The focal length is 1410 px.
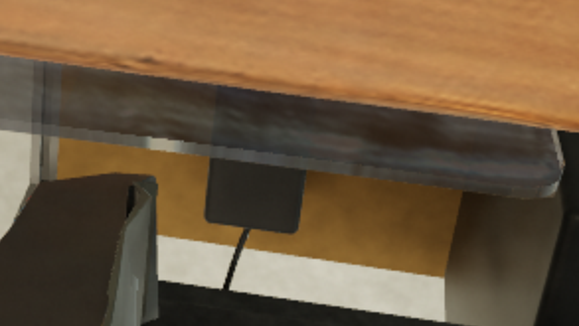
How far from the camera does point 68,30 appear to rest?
0.305 meters

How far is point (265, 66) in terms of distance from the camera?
0.306m

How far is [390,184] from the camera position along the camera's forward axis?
0.910m

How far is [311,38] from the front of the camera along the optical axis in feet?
0.989

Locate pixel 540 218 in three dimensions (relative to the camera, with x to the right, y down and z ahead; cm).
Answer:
(10.7, 2.4, 59.9)

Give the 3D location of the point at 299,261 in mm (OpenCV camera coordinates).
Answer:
(8, 81, 1154)

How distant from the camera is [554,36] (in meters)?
0.296

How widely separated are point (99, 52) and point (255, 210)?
22.49 inches

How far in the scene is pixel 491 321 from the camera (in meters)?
0.697

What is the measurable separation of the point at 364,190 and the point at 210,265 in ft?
0.925

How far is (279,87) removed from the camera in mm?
310

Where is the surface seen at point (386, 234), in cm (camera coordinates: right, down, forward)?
(6.4, 4.7, 93.1)

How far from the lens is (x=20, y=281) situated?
0.416 feet

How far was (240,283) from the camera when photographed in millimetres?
1171
